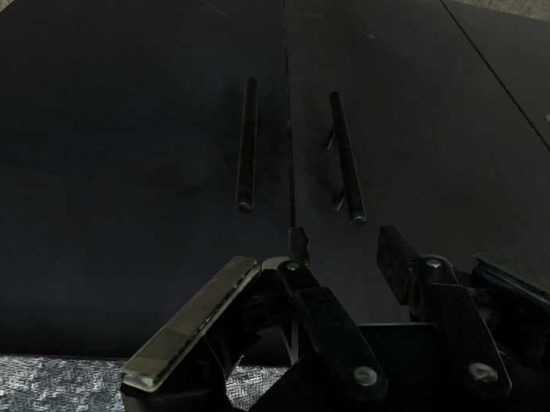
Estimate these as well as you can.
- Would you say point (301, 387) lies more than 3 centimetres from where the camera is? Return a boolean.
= true
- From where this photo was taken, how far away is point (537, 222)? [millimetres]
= 318
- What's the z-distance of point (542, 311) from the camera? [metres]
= 0.101
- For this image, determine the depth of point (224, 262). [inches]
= 9.2
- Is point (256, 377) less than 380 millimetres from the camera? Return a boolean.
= true
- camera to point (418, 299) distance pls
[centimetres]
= 12.8
